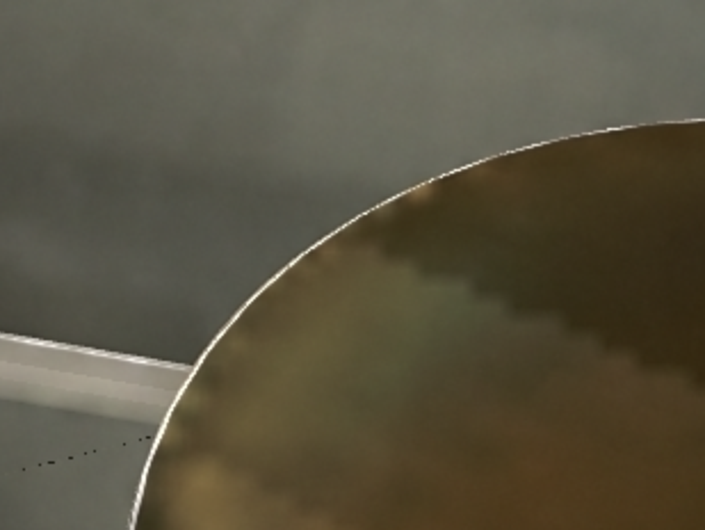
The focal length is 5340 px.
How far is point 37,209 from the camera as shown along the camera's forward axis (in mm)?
647

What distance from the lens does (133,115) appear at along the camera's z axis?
632 millimetres

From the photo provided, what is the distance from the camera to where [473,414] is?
47.2cm

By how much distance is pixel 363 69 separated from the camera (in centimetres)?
61.9

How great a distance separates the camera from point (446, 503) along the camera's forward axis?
46.4 cm

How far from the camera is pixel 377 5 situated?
61.2 centimetres

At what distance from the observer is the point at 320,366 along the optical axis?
47.5cm

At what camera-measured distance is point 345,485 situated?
0.47 meters
